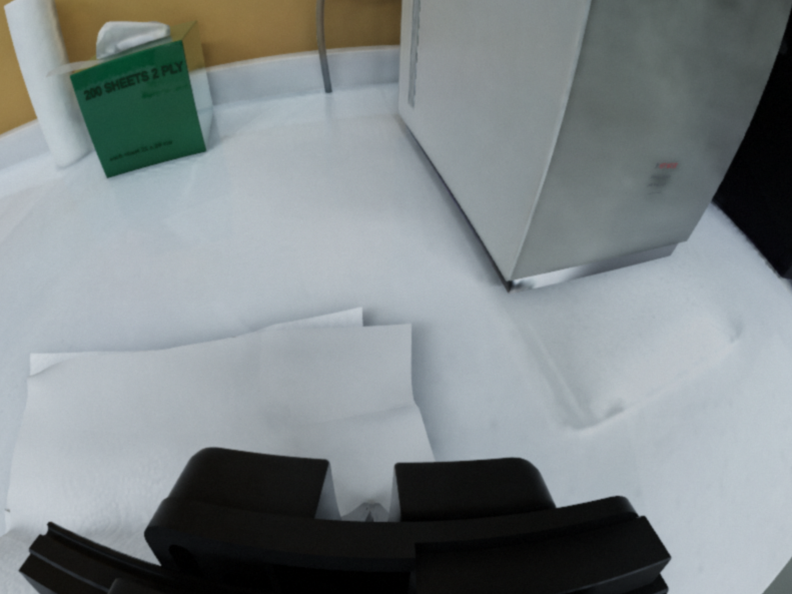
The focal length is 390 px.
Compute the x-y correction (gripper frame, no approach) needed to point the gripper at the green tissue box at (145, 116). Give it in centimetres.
22 to the left, then 19 up

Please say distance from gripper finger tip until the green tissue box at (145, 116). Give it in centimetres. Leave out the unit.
36

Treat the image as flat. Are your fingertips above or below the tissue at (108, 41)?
Below.

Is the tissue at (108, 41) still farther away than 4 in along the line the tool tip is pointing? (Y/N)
Y.

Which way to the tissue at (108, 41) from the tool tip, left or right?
left

